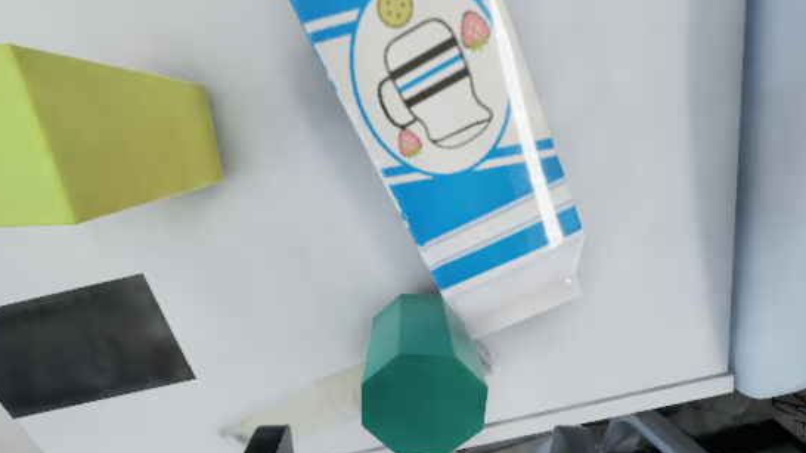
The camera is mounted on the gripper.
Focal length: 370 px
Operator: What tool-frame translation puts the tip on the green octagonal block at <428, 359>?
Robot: right: 3 mm, then up: 15 mm, then forward: 10 mm
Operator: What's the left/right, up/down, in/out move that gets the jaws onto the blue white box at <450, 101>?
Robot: right: 6 mm, then up: 80 mm, then forward: 10 mm
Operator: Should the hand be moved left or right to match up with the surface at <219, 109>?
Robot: left
